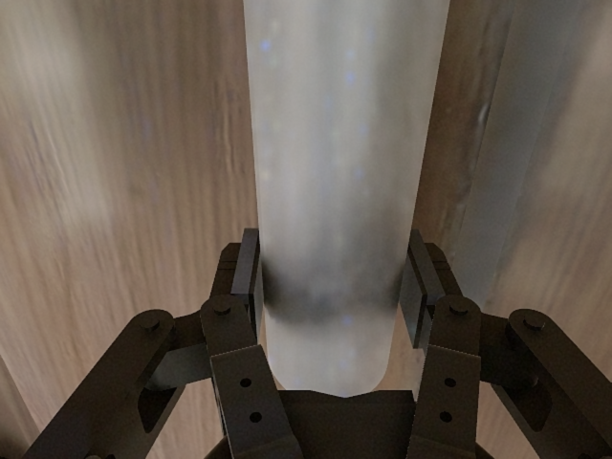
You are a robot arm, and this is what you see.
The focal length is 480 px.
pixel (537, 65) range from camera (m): 0.146
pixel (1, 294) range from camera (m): 0.273
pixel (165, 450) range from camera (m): 0.335
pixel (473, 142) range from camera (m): 0.164
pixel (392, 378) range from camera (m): 0.241
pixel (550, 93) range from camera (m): 0.150
